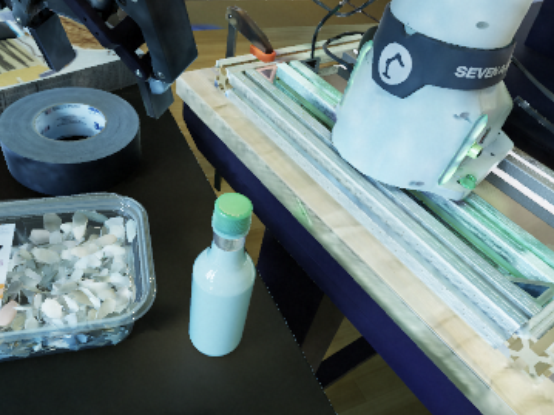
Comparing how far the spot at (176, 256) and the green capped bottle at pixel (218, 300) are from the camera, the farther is the spot at (176, 256).
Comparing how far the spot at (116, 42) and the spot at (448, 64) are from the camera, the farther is the spot at (448, 64).
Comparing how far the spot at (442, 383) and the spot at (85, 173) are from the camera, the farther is the spot at (85, 173).
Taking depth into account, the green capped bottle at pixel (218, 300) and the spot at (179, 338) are 9.7 centimeters apart.
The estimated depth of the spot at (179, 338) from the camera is 39.5 centimeters.
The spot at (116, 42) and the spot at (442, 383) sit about 38.3 centimeters from each other.
